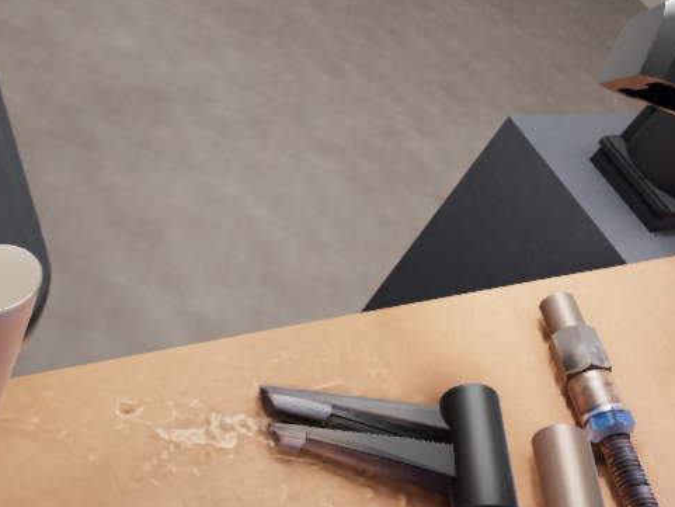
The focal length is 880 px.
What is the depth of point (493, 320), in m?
0.414
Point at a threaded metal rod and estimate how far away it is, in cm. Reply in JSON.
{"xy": [588, 364], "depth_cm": 38.8}
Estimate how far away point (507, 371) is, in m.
0.395
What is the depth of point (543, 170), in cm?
53.5
